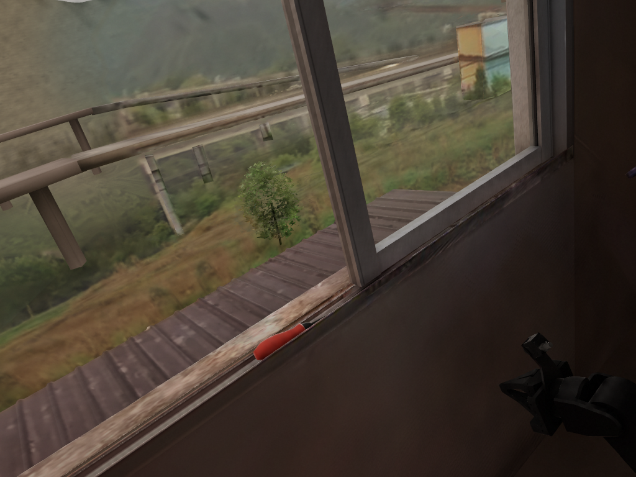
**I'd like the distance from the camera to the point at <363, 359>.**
around 0.779 meters

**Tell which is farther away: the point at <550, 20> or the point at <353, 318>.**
the point at <550, 20>

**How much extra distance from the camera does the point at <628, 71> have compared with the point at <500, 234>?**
around 0.228 meters

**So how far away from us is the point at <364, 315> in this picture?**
around 0.759 meters

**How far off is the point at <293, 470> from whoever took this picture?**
around 0.730 meters

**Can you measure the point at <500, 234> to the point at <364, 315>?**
around 0.401 meters

